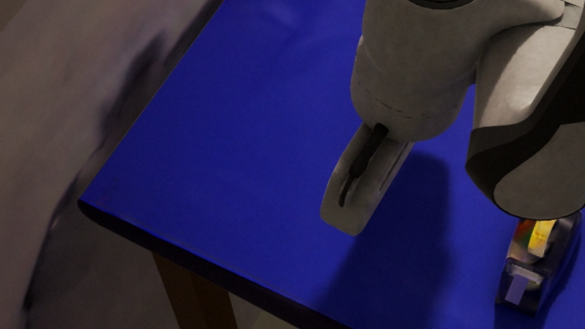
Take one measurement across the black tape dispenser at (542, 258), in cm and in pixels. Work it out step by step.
Physical size: about 5.1 cm
Opposite edges: (509, 245), (565, 267)
Size in pixels = sqrt((565 - 509)^2 + (267 - 245)^2) = 60 px
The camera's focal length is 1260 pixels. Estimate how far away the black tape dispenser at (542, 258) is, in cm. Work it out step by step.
Depth = focal length * physical size / size in pixels = 1260 * 5.1 / 60 = 107.1 cm
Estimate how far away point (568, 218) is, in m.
1.06
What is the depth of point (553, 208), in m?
0.84
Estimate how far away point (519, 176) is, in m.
0.82
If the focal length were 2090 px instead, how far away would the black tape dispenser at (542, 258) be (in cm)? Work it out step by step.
Depth = focal length * physical size / size in pixels = 2090 * 5.1 / 60 = 177.7 cm
